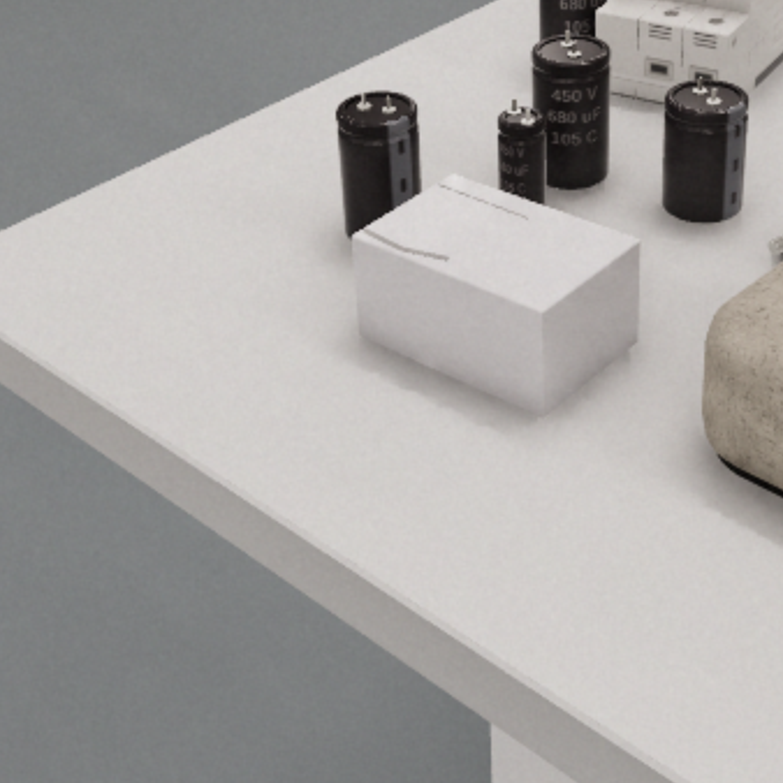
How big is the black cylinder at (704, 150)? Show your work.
True span ≈ 5.4 cm
Opposite edges: (700, 224), (708, 78)
Apparent span = sqrt((708 - 700)^2 + (224 - 78)^2) = 146 px
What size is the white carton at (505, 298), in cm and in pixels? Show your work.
True span ≈ 9.8 cm
Opposite edges: (352, 244), (634, 343)
Apparent span = sqrt((634 - 352)^2 + (343 - 244)^2) = 299 px
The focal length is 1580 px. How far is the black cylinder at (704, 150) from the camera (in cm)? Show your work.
Distance = focal length * true span / apparent span = 1580 * 5.4 / 146 = 58.4 cm
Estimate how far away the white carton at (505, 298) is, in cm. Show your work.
Distance = focal length * true span / apparent span = 1580 * 9.8 / 299 = 51.8 cm
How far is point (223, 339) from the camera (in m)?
0.545
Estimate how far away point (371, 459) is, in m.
0.481
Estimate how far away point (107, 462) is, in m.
1.658
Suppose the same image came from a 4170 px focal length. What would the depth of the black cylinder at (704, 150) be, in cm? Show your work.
Distance = focal length * true span / apparent span = 4170 * 5.4 / 146 = 154.2 cm
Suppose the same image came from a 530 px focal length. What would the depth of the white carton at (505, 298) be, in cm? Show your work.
Distance = focal length * true span / apparent span = 530 * 9.8 / 299 = 17.4 cm
